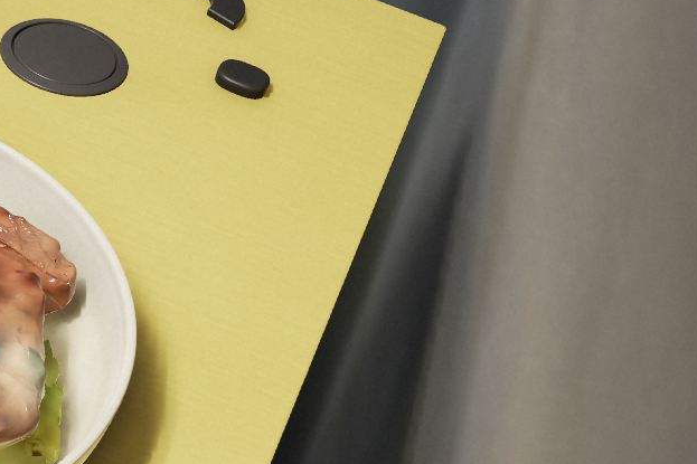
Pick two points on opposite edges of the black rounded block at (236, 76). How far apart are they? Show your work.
Physical size ≈ 2.4 cm
Edges: (218, 69), (268, 89)
Size in pixels = √((268 − 218)² + (89 − 69)²) = 54 px
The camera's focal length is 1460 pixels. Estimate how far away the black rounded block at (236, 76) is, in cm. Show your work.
Distance = focal length × physical size / size in pixels = 1460 × 2.4 / 54 = 64.9 cm
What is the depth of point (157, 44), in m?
0.67
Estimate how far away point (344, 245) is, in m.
0.59
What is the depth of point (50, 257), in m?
0.51
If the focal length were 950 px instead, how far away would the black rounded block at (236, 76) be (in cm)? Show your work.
Distance = focal length × physical size / size in pixels = 950 × 2.4 / 54 = 42.2 cm
